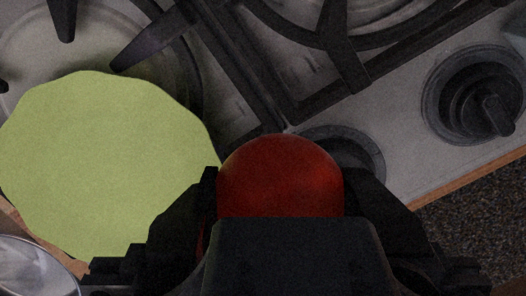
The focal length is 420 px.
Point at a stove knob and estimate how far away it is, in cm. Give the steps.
Pixel: (489, 94)
Endpoints: (480, 61), (480, 137)
Size in the image = 137 - 61 = 76 px
Real size ≈ 3.4 cm
Depth = focal length × real size / size in the image = 420 × 3.4 / 76 = 18.8 cm
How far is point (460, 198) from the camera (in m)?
0.866
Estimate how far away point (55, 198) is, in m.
0.195
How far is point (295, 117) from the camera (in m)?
0.192
